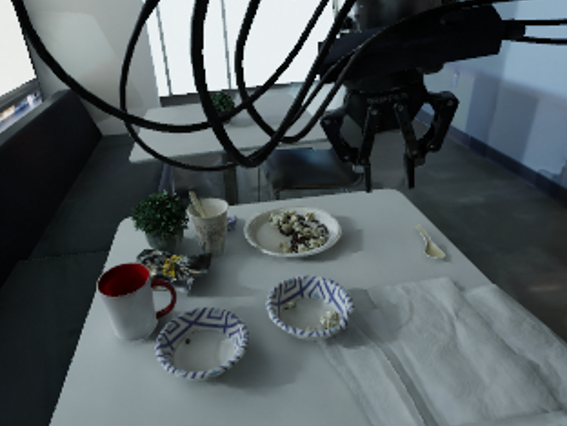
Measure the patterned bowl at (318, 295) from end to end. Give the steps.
True size: about 14.5 cm
Endpoints: (267, 307), (353, 307)
Size in pixels = 353 - 267 = 86 px
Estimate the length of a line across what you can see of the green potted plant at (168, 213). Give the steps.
True size: about 12.3 cm
Endpoints: (145, 237), (183, 199)
Size in pixels = sqrt((183 - 145)^2 + (237 - 199)^2) = 54 px
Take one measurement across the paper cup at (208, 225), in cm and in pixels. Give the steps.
True size: about 12.2 cm
Endpoints: (208, 198), (208, 253)
Size in pixels = 253 - 198 = 55 px
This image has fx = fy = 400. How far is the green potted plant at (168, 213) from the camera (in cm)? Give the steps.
Distance = focal length * true size / size in pixels = 400 * 12.3 / 54 = 91.1 cm
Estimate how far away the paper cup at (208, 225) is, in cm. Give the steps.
Distance = focal length * true size / size in pixels = 400 * 12.2 / 55 = 88.7 cm
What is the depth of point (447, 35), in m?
0.303
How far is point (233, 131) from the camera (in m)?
1.663
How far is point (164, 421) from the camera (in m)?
0.568
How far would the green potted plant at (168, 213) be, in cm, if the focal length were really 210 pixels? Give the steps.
Distance = focal length * true size / size in pixels = 210 * 12.3 / 54 = 47.8 cm
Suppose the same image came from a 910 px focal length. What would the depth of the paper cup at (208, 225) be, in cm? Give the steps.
Distance = focal length * true size / size in pixels = 910 * 12.2 / 55 = 201.9 cm
